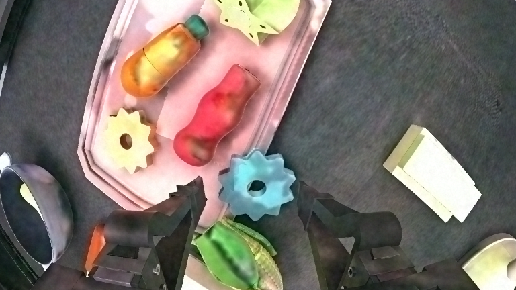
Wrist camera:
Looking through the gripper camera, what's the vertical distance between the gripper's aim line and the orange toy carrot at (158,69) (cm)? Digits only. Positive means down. -7.5
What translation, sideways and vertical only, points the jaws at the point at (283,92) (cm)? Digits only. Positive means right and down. (+2.0, -6.0)
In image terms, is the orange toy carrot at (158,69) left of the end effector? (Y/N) Y
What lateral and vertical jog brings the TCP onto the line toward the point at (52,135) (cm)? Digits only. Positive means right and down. (-21.7, -1.7)
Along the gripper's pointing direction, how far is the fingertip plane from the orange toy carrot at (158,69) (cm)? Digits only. 1.6
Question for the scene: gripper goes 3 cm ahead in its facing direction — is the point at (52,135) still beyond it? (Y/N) Y
